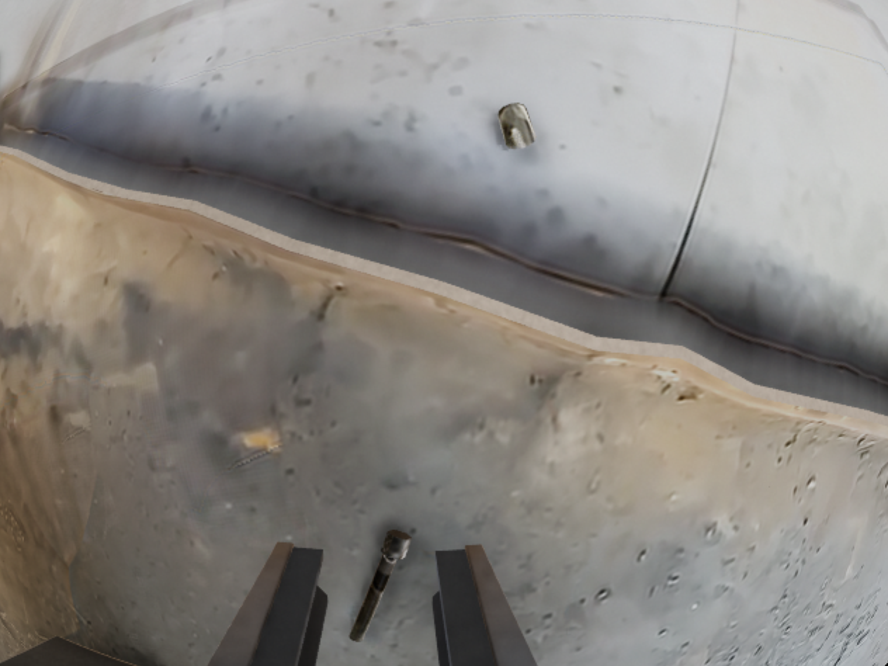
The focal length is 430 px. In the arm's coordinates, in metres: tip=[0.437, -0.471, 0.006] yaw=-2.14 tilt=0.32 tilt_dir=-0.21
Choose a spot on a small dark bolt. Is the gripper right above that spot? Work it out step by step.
Small dark bolt: at (392, 550)
Going straight down, the gripper lands at: (399, 526)
Gap right in the image ~ -0.002 m
Gap up in the image ~ -0.007 m
Image right, in the arm's axes = (cos(yaw), sin(yaw)) = (cos(-2.14), sin(-2.14)) = (-0.539, -0.842)
Image up, in the arm's axes = (-sin(yaw), cos(yaw)) = (0.842, -0.539)
Move = gap right * image right + gap up * image up = -0.002 * (-0.539, -0.842) + (-0.007) * (0.842, -0.539) = (-0.005, 0.005) m
Goal = tip + move = (0.437, -0.471) + (-0.005, 0.005) = (0.432, -0.466) m
Distance to move = sqrt((-0.005)**2 + 0.005**2) = 0.007 m
Lined up (within 0.02 m)? 0.007 < 0.02, so yes
